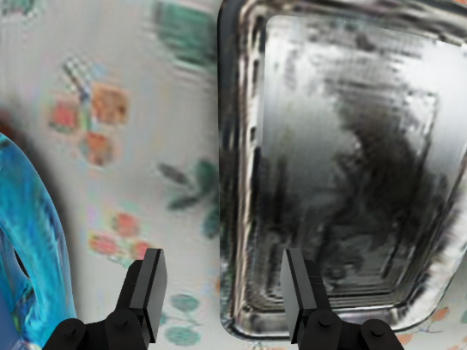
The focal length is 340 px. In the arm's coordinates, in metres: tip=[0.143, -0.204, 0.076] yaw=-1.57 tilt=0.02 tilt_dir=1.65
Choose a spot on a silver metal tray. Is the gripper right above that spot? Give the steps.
Silver metal tray: pixel (405, 165)
Where the gripper would land: (225, 208)
Gap right in the image ≈ 0.112 m
Gap up in the image ≈ 0.024 m
Image right, in the arm's axes = (cos(yaw), sin(yaw)) = (cos(-1.57), sin(-1.57)) = (0.001, -1.000)
Image up, in the arm's axes = (-sin(yaw), cos(yaw)) = (1.000, 0.001)
Move = gap right × image right + gap up × image up = 0.112 × (0.001, -1.000) + 0.024 × (1.000, 0.001) = (0.024, -0.112) m
Target = tip + move = (0.143, -0.204) + (0.024, -0.112) = (0.167, -0.316) m
Distance to move = √(0.024² + (-0.112)²) = 0.115 m
Lined up (within 0.02 m)? 0.115 ≥ 0.02, so no
